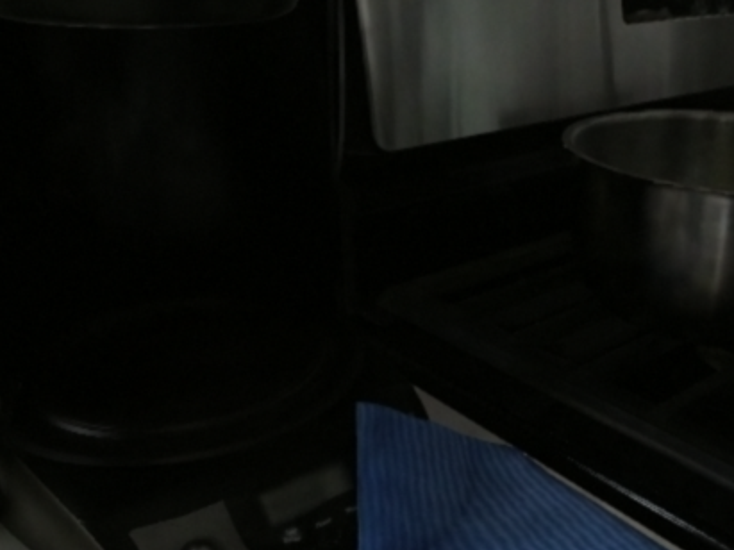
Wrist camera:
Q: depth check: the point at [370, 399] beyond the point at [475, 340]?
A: no
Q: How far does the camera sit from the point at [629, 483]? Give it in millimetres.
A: 417
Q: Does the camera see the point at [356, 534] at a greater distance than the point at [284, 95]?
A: no
